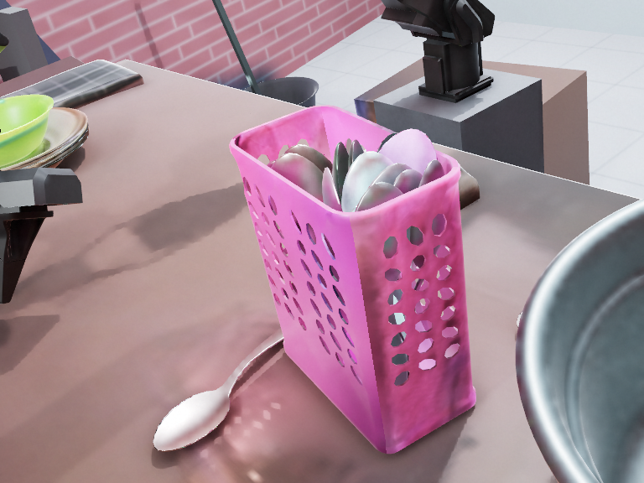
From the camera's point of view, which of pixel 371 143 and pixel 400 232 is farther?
pixel 371 143

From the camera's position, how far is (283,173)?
1.319 ft

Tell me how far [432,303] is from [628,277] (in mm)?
104

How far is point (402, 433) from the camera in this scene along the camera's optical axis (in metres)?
0.417

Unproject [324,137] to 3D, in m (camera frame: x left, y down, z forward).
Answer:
(-0.001, -0.066, 0.472)

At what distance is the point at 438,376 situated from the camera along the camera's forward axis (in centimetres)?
41.2

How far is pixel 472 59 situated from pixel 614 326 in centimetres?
53.2

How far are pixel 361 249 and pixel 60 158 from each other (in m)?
0.592

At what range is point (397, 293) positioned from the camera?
396 millimetres

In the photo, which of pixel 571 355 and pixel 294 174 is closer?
pixel 571 355

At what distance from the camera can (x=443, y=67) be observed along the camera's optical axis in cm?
84.3

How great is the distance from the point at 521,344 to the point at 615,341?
0.091 metres

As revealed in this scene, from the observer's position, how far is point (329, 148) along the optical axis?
0.476 m

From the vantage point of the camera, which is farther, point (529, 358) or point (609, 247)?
point (609, 247)

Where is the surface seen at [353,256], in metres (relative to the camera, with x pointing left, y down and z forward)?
(-0.015, 0.007, 0.351)

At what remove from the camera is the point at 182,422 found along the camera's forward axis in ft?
1.544

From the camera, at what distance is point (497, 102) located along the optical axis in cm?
83.5

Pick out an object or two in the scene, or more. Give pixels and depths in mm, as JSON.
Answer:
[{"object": "pink plastic basket", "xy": [355, 293], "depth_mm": 363}]
